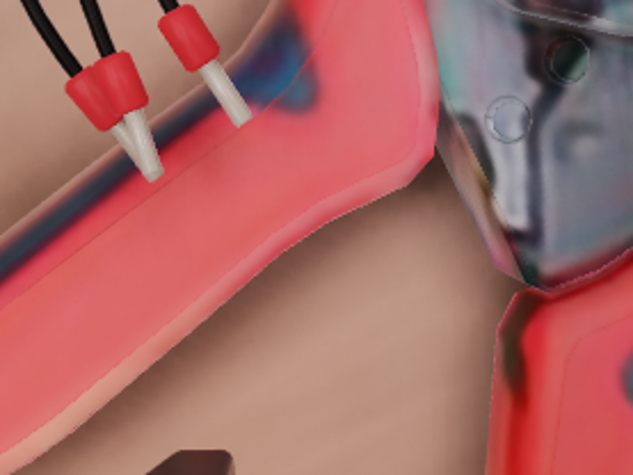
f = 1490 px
Input: Based on this photo, what's the distance between the surface at (231, 352) and the surface at (30, 444) in centimetres?
Output: 3.9
Input: quick q: the surface at (593, 380) under 30 centimetres from the cam? Yes or no?
Output: yes
Input: Checking: how far is the surface at (231, 352) from my camera right now in centimetres?
Output: 23.8
Input: Between the surface at (325, 252) and the surface at (593, 380), how far is it in centimetres?
Output: 4.7
Input: Compute the depth of the surface at (387, 83) in camera coordinates. (in centimetres)
Output: 21.2
